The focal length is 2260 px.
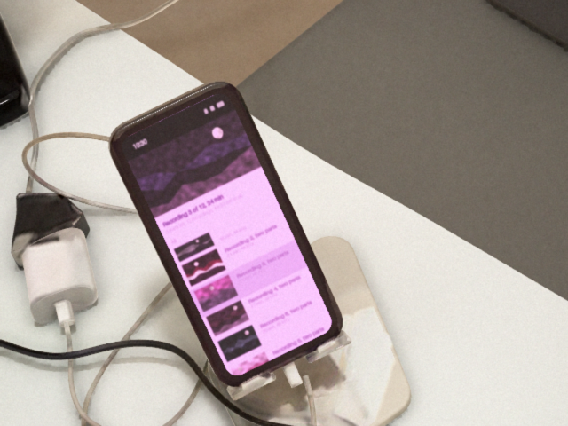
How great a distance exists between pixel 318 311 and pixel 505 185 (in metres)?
0.539

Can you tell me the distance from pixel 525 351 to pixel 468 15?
0.649 meters

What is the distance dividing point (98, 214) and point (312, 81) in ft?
1.592

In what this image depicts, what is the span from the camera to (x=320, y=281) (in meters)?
1.284

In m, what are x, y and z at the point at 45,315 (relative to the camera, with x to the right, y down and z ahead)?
(-0.149, 0.064, 1.407)

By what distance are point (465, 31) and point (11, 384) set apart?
0.669 metres

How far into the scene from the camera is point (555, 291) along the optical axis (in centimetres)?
172.1

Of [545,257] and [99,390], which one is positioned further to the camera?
[545,257]

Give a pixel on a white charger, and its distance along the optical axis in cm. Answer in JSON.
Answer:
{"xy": [60, 285], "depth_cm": 140.0}

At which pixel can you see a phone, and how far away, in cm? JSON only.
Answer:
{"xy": [231, 280], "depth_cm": 127.4}

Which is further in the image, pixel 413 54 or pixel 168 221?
pixel 413 54

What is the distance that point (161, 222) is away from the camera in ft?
4.134

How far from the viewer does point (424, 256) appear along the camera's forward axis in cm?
138.7

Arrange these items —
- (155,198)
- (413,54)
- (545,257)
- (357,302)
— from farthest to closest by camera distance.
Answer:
(413,54)
(545,257)
(357,302)
(155,198)

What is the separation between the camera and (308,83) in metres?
1.912

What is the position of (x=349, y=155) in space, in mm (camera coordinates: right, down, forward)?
(54, -47, 1851)

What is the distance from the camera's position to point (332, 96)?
189.8 centimetres

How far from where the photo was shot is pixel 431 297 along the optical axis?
1.366m

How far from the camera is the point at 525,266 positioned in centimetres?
174.2
